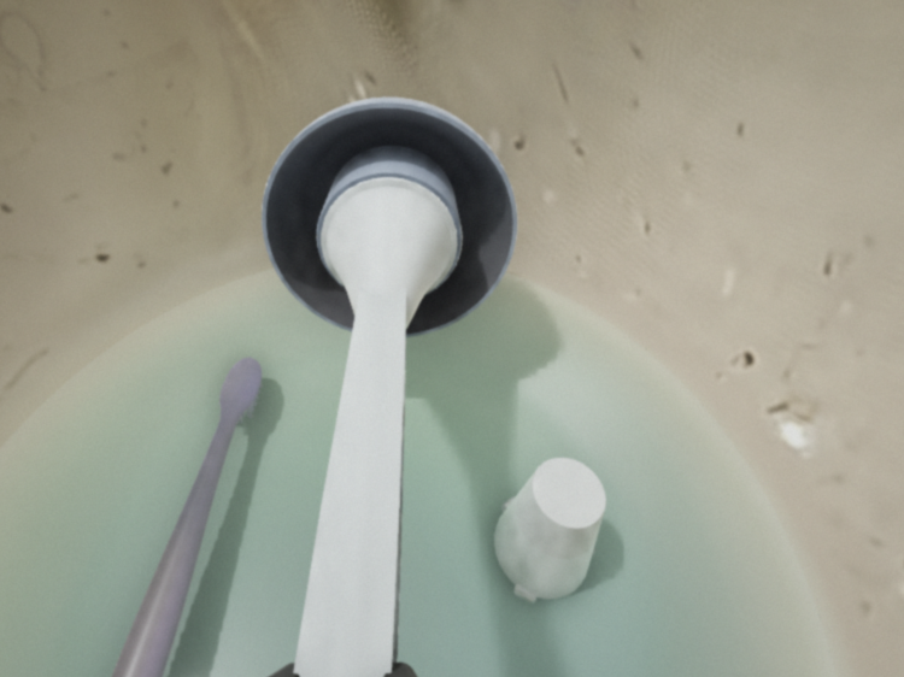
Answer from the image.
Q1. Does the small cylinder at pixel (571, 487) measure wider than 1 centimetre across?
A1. Yes

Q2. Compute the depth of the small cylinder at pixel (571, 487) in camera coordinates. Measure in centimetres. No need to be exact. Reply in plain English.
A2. The distance from the camera to the small cylinder at pixel (571, 487) is 17 centimetres.

